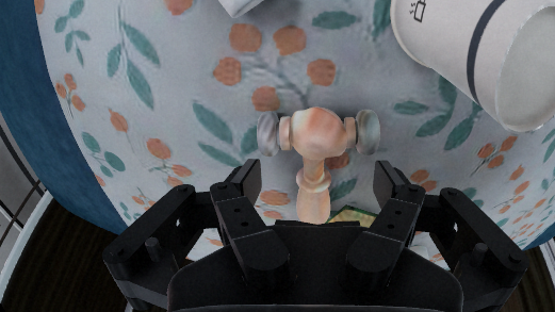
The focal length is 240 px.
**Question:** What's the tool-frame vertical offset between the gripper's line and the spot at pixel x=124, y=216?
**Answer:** down: 15.3 cm

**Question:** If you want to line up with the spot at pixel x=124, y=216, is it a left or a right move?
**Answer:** left

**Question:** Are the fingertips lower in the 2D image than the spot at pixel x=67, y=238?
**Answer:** no

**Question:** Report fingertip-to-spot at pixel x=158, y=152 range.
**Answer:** roughly 15.8 cm

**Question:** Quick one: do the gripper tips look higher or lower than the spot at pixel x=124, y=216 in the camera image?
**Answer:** higher

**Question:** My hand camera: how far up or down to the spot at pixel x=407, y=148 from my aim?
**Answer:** up: 0.3 cm

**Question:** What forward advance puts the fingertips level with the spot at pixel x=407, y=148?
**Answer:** roughly 4.3 cm

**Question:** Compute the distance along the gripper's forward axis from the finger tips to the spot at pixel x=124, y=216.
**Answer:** roughly 10.6 cm

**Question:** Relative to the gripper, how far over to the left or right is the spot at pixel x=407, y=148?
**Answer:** right: 7.5 cm

